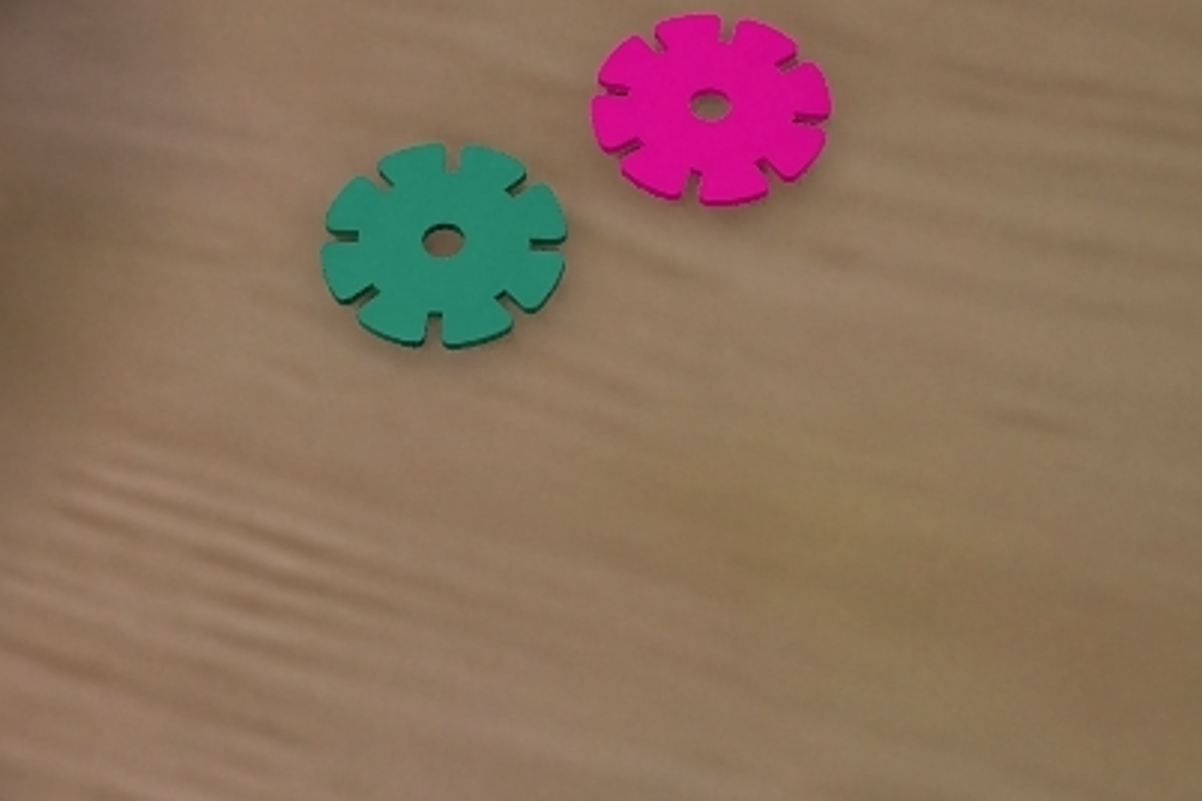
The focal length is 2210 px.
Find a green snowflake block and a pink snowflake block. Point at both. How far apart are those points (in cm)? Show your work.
Green snowflake block: at (438, 282), depth ≈ 29.1 cm
Pink snowflake block: at (668, 88), depth ≈ 30.7 cm
Difference across the image ≈ 4.2 cm
Depth difference = 30.7 - 29.1 = 1.6 cm
Straight-line distance = √(difference across the image² + depth difference²) = √(4.2² + 1.6²) = 4.5 cm
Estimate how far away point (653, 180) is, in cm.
29.8
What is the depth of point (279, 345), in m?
0.290
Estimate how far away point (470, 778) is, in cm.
25.6
